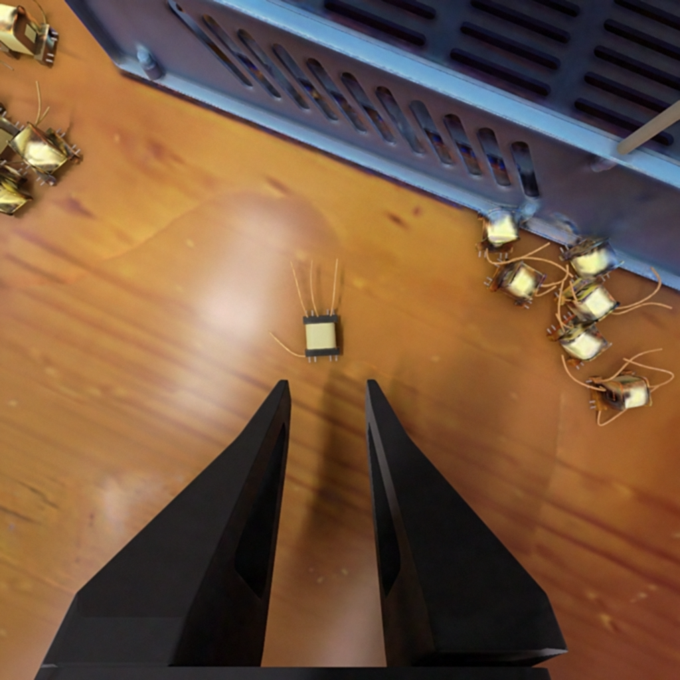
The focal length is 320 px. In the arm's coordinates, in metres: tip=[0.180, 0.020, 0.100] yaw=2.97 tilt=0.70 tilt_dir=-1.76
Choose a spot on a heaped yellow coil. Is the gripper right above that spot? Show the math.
Heaped yellow coil: pixel (18, 194)
Going straight down, the gripper lands at: (330, 375)
Gap right in the image ≈ -0.144 m
Gap up in the image ≈ 0.087 m
Image right, in the arm's axes = (cos(yaw), sin(yaw)) = (cos(2.97), sin(2.97)) = (-0.985, 0.171)
Image up, in the arm's axes = (-sin(yaw), cos(yaw)) = (-0.171, -0.985)
Move = gap right × image right + gap up × image up = -0.144 × (-0.985, 0.171) + 0.087 × (-0.171, -0.985) = (0.127, -0.110) m
New position = tip + move = (0.180, 0.020) + (0.127, -0.110) = (0.307, -0.090) m
Distance to move = √(0.127² + (-0.110)²) = 0.168 m
Lined up (within 0.02 m)? 0.168 ≥ 0.02, so no
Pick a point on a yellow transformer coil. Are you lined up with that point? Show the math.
Yellow transformer coil: pixel (323, 335)
Going straight down, the gripper lands at: (330, 375)
Gap right in the image ≈ -0.003 m
Gap up in the image ≈ 0.021 m
Image right, in the arm's axes = (cos(yaw), sin(yaw)) = (cos(2.97), sin(2.97)) = (-0.985, 0.171)
Image up, in the arm's axes = (-sin(yaw), cos(yaw)) = (-0.171, -0.985)
Move = gap right × image right + gap up × image up = -0.003 × (-0.985, 0.171) + 0.021 × (-0.171, -0.985) = (-0.001, -0.021) m
New position = tip + move = (0.180, 0.020) + (-0.001, -0.021) = (0.179, -0.001) m
Distance to move = √((-0.001)² + (-0.021)²) = 0.021 m
Lined up (within 0.02 m)? 0.021 ≥ 0.02, so no
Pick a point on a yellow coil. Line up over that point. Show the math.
Yellow coil: pixel (627, 398)
Going straight down, the gripper lands at: (330, 375)
Gap right in the image ≈ 0.138 m
Gap up in the image ≈ -0.008 m
Image right, in the arm's axes = (cos(yaw), sin(yaw)) = (cos(2.97), sin(2.97)) = (-0.985, 0.171)
Image up, in the arm's axes = (-sin(yaw), cos(yaw)) = (-0.171, -0.985)
Move = gap right × image right + gap up × image up = 0.138 × (-0.985, 0.171) + (-0.008) × (-0.171, -0.985) = (-0.135, 0.031) m
New position = tip + move = (0.180, 0.020) + (-0.135, 0.031) = (0.045, 0.051) m
Distance to move = √((-0.135)² + 0.031²) = 0.139 m
Lined up already (within 0.02 m)? 0.139 ≥ 0.02, so no
